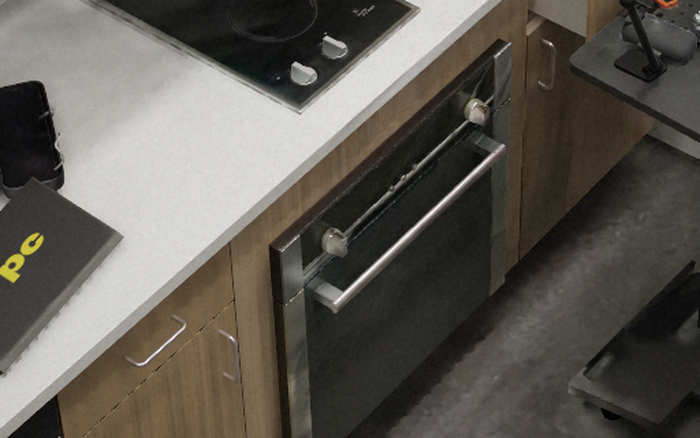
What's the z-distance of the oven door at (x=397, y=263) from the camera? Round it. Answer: Approx. 4.0m.
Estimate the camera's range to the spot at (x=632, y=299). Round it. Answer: Approx. 4.6m.
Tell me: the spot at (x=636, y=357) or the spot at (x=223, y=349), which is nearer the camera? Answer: The spot at (x=223, y=349).
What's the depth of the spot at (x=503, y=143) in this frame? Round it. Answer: Approx. 4.2m.
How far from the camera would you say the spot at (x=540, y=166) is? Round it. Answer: Approx. 4.4m.
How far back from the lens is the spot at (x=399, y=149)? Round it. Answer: Approx. 3.9m.
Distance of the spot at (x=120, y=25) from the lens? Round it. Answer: Approx. 3.9m.
